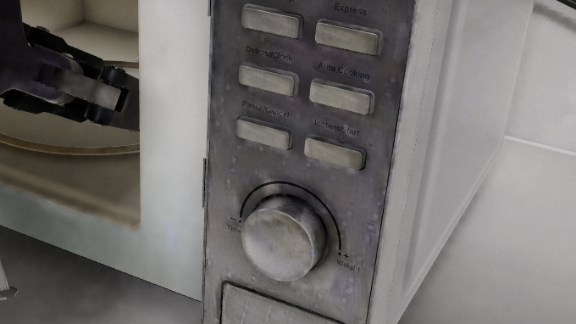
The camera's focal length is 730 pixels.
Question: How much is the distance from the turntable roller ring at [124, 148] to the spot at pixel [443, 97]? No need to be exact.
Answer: About 9 inches.

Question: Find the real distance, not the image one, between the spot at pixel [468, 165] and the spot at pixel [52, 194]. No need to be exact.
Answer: 9 inches or so.

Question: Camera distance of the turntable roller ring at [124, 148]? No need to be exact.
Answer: Looks like 18 inches.

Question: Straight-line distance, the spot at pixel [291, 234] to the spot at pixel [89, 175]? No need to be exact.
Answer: I get 7 inches.

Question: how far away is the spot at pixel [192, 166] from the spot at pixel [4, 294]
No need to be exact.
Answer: My estimate is 4 inches.

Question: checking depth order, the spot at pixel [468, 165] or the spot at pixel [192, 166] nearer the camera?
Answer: The spot at pixel [192, 166] is nearer the lens.

